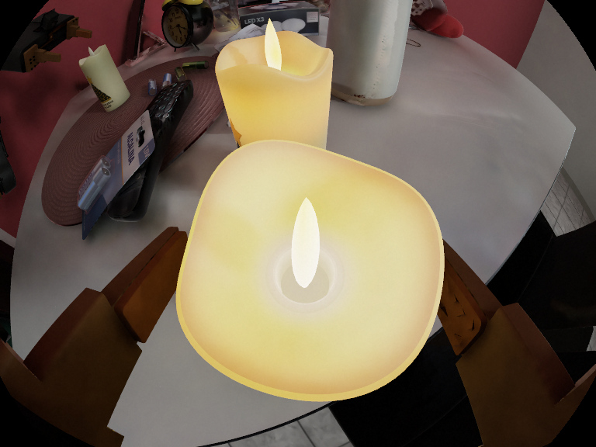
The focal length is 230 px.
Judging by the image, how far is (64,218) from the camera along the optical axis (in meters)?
0.170

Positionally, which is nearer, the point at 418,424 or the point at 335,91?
the point at 335,91

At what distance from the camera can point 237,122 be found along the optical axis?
0.308 feet

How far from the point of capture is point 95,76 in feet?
0.657

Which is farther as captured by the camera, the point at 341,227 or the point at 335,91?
the point at 335,91

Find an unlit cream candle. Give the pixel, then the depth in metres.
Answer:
(93, 67), 0.187 metres

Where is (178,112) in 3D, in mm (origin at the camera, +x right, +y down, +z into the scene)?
(-127, -118, 203)

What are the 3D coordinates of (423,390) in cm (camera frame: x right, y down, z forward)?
(27.8, 37.1, 36.4)

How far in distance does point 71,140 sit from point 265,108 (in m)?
0.430

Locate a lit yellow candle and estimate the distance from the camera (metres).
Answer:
(268,304), 0.049 metres

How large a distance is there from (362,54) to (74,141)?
17.40 inches

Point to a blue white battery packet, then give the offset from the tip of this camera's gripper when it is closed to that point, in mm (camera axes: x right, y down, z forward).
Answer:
[135,155], offset (-140, -66, 90)

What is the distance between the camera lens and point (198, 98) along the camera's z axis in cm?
24.4

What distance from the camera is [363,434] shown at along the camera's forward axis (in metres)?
0.330

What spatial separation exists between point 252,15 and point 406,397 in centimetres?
82.0

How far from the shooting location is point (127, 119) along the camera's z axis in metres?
0.242

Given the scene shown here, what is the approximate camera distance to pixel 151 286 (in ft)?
0.155

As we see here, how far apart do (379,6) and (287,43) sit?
0.410 feet

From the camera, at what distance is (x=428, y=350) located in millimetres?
407

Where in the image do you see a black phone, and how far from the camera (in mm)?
(136, 28), 313 mm

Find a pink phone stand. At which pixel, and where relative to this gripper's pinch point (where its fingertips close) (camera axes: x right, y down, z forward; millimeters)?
[129,63], offset (-429, -414, 304)

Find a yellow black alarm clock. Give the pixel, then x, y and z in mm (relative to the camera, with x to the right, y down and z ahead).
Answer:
(192, 23), at (-198, -376, 286)

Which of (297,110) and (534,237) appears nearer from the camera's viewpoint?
(297,110)
